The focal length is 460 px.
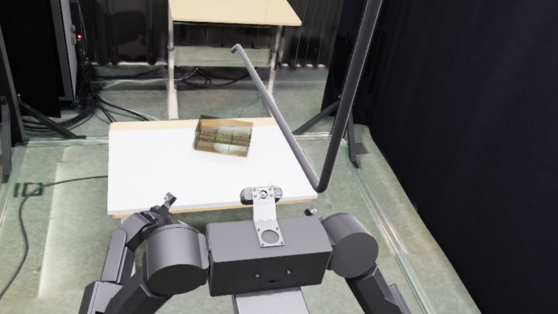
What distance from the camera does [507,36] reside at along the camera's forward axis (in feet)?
5.981

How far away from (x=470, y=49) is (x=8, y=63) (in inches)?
95.22

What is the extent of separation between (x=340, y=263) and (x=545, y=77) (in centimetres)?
116.1

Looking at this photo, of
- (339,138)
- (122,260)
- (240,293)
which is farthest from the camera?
(122,260)

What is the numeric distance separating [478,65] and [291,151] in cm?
89.1

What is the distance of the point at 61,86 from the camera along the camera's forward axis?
2.978 meters

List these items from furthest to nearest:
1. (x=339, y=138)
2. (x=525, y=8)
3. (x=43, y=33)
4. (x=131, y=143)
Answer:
(x=43, y=33), (x=131, y=143), (x=525, y=8), (x=339, y=138)

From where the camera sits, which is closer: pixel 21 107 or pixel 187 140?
pixel 187 140

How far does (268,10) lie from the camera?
2.967 m

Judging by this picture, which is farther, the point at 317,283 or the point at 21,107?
the point at 21,107

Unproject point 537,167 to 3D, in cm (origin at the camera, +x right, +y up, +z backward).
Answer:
(95.8, -3.9, -172.8)

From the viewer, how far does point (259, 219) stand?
1026mm

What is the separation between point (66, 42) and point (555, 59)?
260.1 cm

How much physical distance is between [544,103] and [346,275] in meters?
1.111

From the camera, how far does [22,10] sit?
238.1 centimetres

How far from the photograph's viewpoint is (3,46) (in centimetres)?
238.1

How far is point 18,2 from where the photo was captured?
234.9 centimetres

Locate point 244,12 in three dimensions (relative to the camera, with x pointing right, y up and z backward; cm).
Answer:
(-21.9, 90.9, -288.8)

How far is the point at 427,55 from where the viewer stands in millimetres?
2438

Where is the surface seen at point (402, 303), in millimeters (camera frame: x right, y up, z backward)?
(333, -395, -1243)

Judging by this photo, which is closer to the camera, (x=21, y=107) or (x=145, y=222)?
(x=145, y=222)

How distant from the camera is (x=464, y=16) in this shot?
81.86 inches

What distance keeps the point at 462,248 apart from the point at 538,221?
52.9 cm
